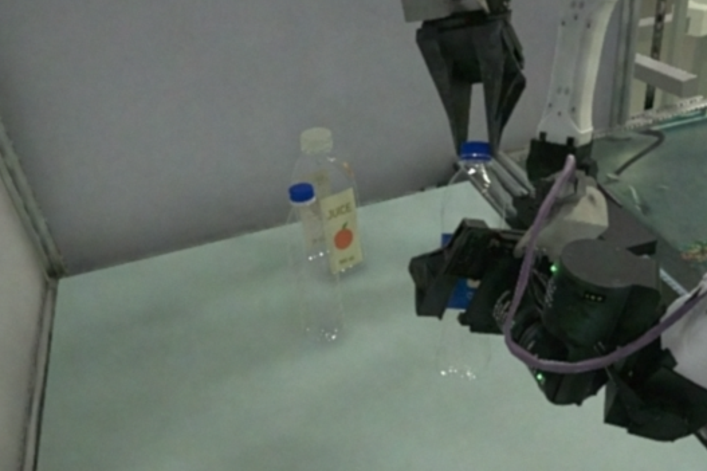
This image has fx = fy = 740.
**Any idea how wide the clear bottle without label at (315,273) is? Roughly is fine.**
Around 0.06 m, I'd say.

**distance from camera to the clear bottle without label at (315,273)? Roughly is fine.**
The depth is 0.92 m.

